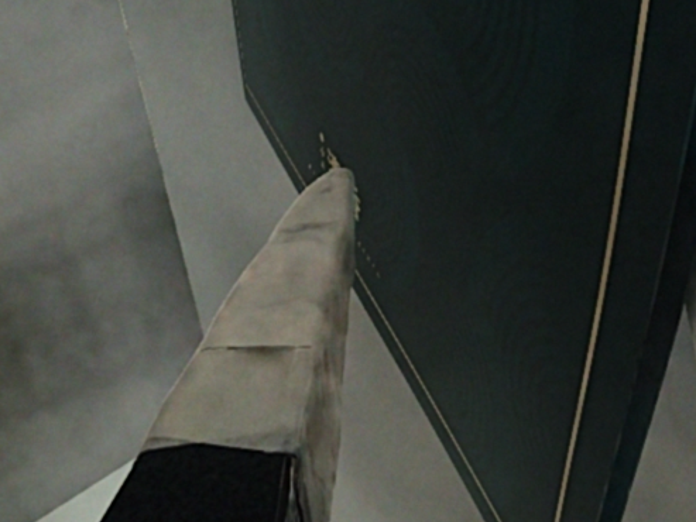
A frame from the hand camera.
Looking through the camera, the point at (332, 229) is about 11 centimetres away.
The point at (475, 291) has a depth from the camera of 18 centimetres.
Seen from the camera, the point at (136, 193) lies at a depth of 60 centimetres.
Looking at the point at (340, 37) and the point at (575, 295), the one further back is the point at (340, 37).
Looking at the point at (542, 123) and the point at (472, 202), the one further back is the point at (472, 202).
